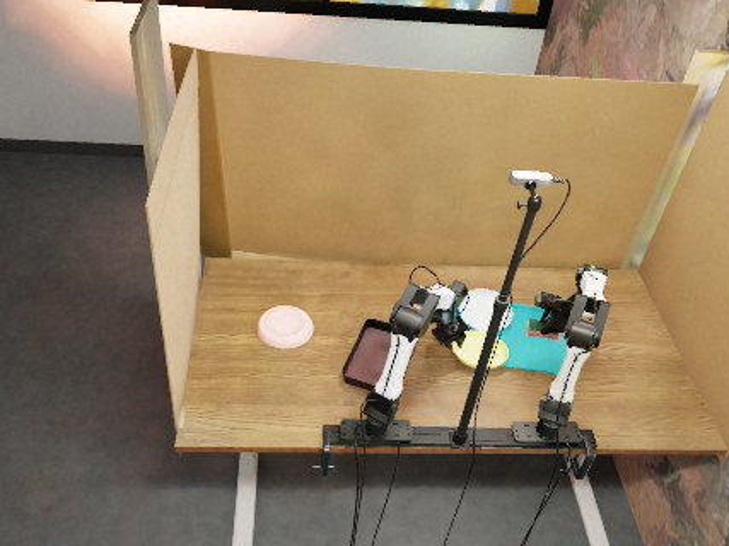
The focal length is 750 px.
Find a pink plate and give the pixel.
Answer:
[289, 331]

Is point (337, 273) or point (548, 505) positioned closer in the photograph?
point (337, 273)

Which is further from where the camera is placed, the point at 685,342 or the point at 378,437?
the point at 685,342

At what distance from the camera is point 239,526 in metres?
2.670

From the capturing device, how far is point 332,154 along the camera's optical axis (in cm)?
242.9

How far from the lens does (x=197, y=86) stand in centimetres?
223.4

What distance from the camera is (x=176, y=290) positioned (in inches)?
80.54

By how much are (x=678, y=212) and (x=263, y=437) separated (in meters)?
1.568

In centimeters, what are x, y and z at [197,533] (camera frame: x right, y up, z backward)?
(-59.6, -92.7, -266.9)

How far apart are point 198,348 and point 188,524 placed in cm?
75.6

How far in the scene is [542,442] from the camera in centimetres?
214.7

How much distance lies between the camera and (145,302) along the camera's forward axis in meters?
3.499

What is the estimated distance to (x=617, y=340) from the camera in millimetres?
2536

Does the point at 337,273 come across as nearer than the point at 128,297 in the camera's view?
Yes

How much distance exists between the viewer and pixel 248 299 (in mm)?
2534

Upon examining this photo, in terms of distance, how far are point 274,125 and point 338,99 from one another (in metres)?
0.227

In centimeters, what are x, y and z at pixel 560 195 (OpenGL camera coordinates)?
(67.5, 26.7, -256.9)

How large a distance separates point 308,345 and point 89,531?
41.99 inches
